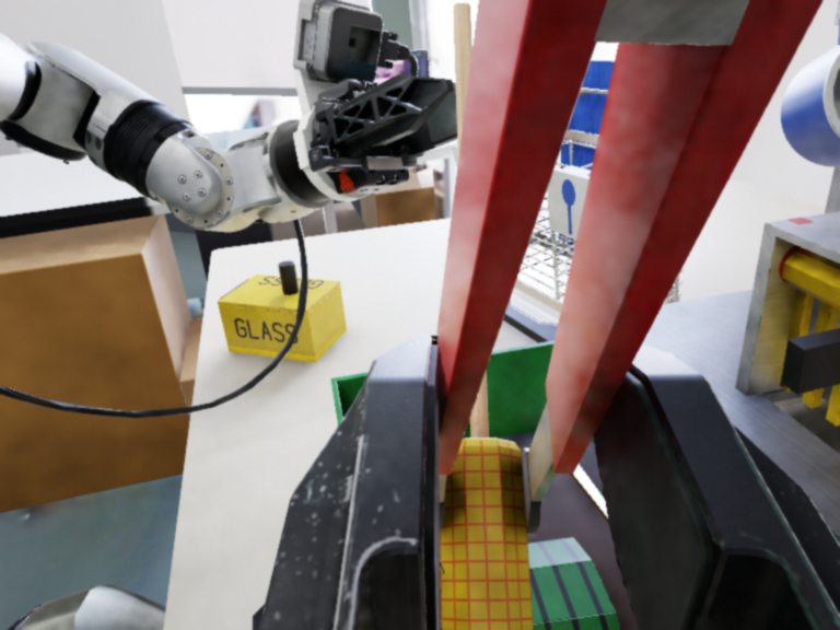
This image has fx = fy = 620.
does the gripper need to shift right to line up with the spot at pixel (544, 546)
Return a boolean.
True
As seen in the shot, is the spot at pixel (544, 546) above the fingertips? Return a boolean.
False
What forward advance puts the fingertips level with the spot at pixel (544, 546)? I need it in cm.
10.3 centimetres
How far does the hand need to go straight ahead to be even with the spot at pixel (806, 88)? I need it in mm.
179 millimetres
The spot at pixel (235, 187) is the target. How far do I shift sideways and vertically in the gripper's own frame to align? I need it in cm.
Left by 15.0 centimetres and down by 9.0 centimetres
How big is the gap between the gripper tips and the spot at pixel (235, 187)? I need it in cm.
36.3 centimetres
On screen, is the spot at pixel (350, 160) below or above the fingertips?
Above
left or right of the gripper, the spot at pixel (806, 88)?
Right
